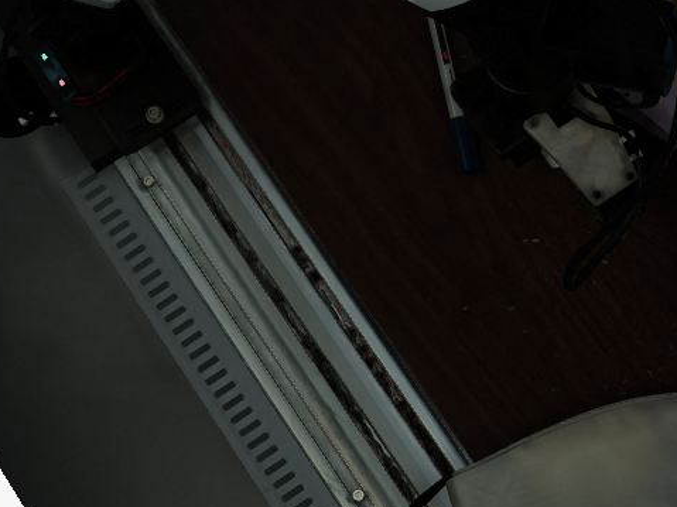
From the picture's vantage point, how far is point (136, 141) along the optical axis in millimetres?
1693

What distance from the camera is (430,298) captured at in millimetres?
1665

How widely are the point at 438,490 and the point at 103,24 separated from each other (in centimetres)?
39.1

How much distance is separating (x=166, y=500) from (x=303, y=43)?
1.154ft

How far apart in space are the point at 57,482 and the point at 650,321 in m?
0.431

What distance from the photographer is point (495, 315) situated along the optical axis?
1655 mm

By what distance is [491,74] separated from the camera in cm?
154.1

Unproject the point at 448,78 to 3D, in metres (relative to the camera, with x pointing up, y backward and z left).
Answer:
(0.127, -1.696, -0.080)

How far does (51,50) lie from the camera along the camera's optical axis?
1.721 metres

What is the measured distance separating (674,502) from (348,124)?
36.9 centimetres

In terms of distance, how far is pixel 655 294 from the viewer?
164.6 centimetres

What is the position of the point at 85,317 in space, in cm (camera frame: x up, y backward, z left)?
(-4.6, -169.0, 18.2)

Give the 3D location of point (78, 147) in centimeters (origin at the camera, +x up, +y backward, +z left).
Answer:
(7.8, -172.7, 19.1)

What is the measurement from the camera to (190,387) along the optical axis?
1.665 meters

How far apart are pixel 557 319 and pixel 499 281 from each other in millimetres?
49

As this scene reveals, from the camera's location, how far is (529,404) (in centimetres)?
163.5

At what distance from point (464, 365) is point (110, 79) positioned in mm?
329

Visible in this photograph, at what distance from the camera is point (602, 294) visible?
165.0cm
